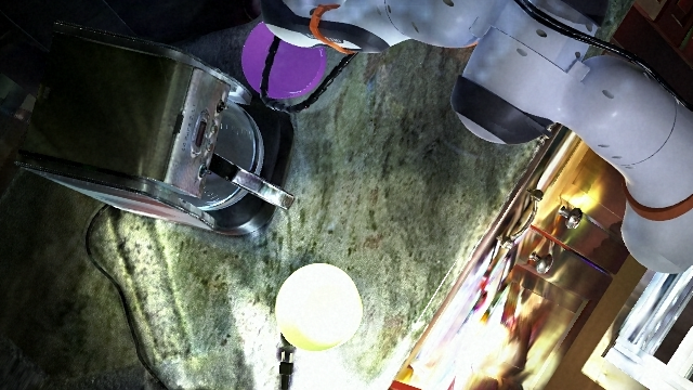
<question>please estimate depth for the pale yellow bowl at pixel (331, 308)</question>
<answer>3.51 m.</answer>
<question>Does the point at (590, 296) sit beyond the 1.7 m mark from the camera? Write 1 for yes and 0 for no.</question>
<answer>1</answer>
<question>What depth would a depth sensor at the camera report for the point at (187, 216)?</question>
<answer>3.43 m.</answer>
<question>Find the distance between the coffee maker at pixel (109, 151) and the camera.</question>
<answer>3.27 m.</answer>
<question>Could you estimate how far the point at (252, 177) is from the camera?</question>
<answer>3.40 m.</answer>
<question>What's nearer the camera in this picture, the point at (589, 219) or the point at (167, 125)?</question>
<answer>The point at (167, 125).</answer>
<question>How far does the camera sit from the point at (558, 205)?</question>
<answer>3.74 m.</answer>
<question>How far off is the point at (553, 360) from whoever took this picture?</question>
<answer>4.15 m.</answer>
